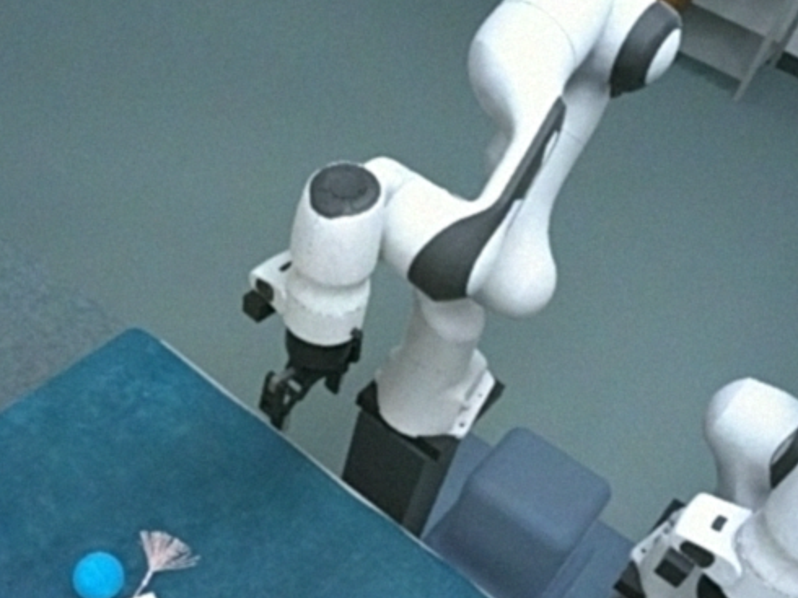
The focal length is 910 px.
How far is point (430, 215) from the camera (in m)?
0.904
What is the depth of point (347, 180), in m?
0.864
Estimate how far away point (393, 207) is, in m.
0.916
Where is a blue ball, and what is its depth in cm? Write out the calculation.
Pixel: (103, 582)
Opposite edges: (73, 576), (123, 576)
Size in pixels = 123 − 73 = 50 px
Real size ≈ 6.4 cm
Distance = focal length × real size ÷ size in pixels = 910 × 6.4 ÷ 50 = 116.5 cm
